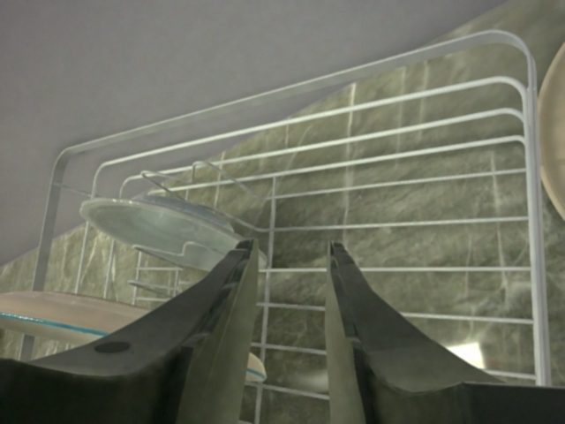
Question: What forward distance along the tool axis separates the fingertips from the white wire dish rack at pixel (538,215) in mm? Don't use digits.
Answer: thirty-nine millimetres

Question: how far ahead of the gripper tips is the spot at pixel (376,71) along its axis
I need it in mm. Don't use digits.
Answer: one hundred thirty-nine millimetres

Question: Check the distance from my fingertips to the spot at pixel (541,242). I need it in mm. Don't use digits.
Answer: one hundred thirteen millimetres

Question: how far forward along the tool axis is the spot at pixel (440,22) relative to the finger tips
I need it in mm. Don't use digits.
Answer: two hundred forty-six millimetres

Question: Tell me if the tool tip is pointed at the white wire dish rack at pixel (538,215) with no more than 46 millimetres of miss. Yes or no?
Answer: no

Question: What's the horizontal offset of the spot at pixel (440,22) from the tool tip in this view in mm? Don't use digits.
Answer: ninety-six millimetres right

